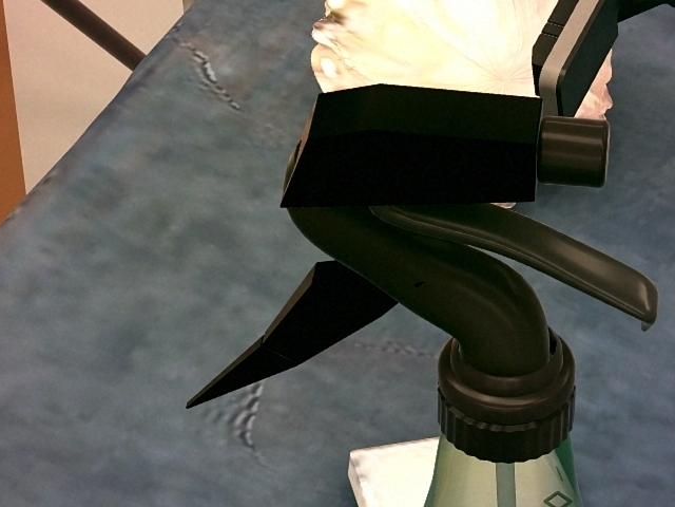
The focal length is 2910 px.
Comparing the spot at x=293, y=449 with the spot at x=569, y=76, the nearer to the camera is the spot at x=569, y=76.
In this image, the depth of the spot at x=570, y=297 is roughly 112 centimeters.
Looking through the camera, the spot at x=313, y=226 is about 65 centimeters away.
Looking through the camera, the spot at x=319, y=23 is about 114 centimeters away.
